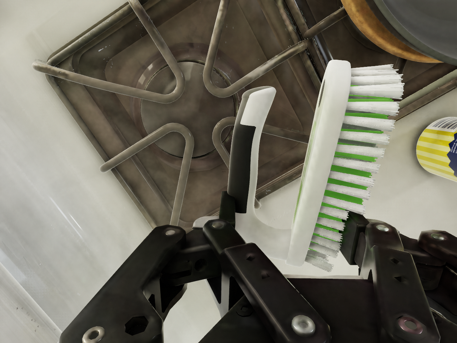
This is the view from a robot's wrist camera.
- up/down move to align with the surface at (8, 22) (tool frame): up 12 centimeters
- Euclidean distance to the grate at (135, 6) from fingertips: 19 centimeters
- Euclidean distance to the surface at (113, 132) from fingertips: 19 centimeters
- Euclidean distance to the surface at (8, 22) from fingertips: 28 centimeters
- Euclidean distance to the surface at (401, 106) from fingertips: 20 centimeters
